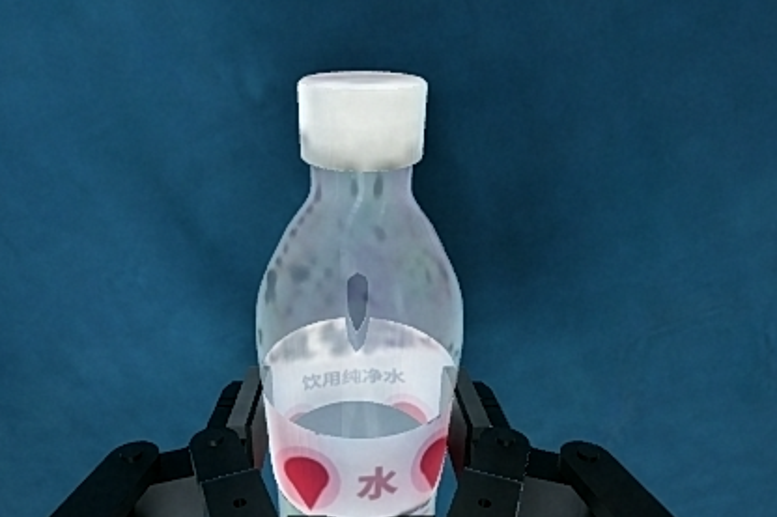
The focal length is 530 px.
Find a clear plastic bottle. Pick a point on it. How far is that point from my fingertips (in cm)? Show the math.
Where the fingertips would meet: at (356, 396), depth: about 17.4 cm
Clear plastic bottle: at (355, 260), depth: about 12.6 cm
Forward = object depth - fingertip depth = 12.6 - 17.4 = -4.8 cm
Right of the fingertips: about -0.1 cm
Down from the fingertips: about -4.0 cm
Total distance = sqrt(forward^2 + right^2 + down^2) = sqrt((-4.8)^2 + (-0.1)^2 + (-4.0)^2) = 6.2 cm
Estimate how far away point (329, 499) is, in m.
0.156
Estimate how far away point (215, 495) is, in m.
0.105
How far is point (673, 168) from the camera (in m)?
0.166
